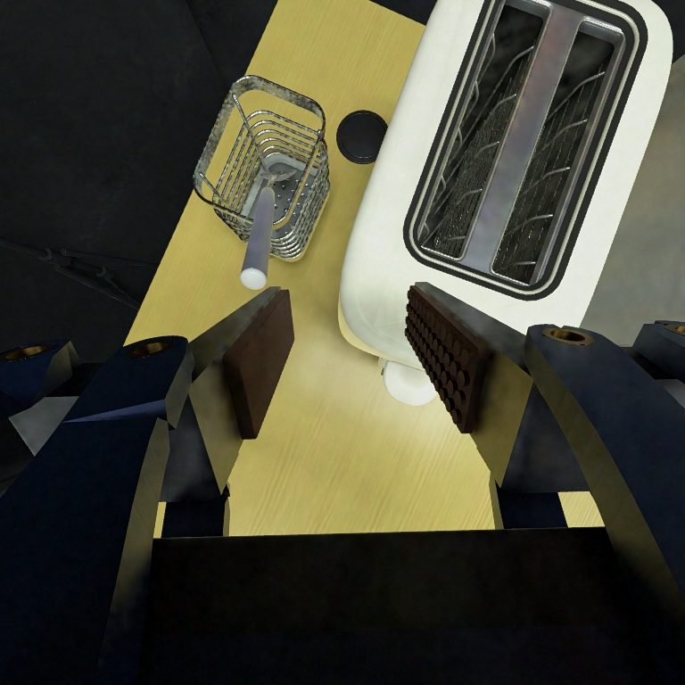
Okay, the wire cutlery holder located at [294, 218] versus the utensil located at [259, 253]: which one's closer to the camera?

The utensil.

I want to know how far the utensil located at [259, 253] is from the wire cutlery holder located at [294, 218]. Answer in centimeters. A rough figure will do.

16 centimeters.

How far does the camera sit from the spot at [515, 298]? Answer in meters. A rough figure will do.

0.14 meters.

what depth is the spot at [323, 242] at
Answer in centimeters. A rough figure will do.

30 centimeters.

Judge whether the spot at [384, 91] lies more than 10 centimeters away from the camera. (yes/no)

Yes.

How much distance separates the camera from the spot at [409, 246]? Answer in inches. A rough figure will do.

5 inches.

